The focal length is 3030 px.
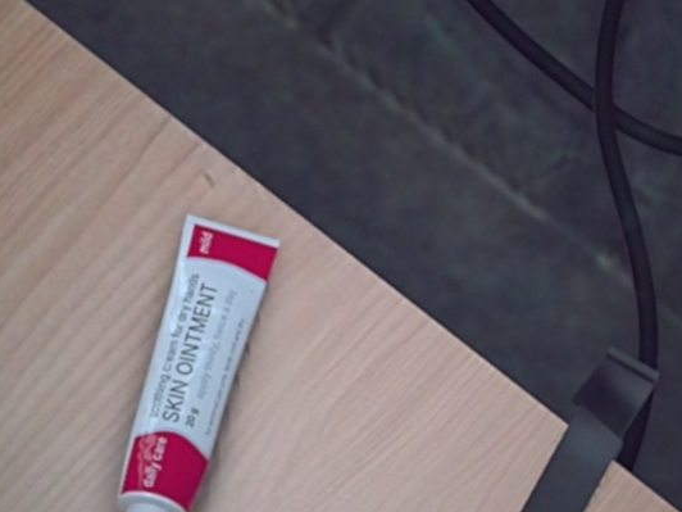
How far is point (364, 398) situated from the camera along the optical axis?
103.5 centimetres

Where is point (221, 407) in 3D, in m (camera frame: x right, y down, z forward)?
(-0.040, 0.051, 1.021)

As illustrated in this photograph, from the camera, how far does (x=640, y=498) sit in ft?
3.36

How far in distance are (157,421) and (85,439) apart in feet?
0.09

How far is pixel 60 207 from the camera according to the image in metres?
1.06

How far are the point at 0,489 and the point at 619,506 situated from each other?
208mm

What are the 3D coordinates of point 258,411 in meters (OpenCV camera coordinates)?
(-0.028, 0.053, 1.030)

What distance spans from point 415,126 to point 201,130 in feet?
0.41

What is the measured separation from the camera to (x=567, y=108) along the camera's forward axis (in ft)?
5.86

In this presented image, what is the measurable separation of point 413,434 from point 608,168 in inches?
29.13

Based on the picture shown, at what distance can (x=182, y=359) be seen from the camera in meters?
1.02

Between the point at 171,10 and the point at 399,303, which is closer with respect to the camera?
the point at 399,303

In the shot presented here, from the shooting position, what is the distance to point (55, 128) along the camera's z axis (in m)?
1.07

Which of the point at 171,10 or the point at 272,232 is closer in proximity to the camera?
the point at 272,232

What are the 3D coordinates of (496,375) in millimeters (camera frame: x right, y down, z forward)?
(54, 41, 1042)

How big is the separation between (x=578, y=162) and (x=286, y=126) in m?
0.17

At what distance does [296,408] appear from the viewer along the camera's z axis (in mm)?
1032

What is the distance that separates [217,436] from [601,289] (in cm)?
73.6

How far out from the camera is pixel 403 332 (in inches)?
41.20

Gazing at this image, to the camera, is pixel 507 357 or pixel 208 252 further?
pixel 507 357

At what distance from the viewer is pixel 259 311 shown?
104.7cm
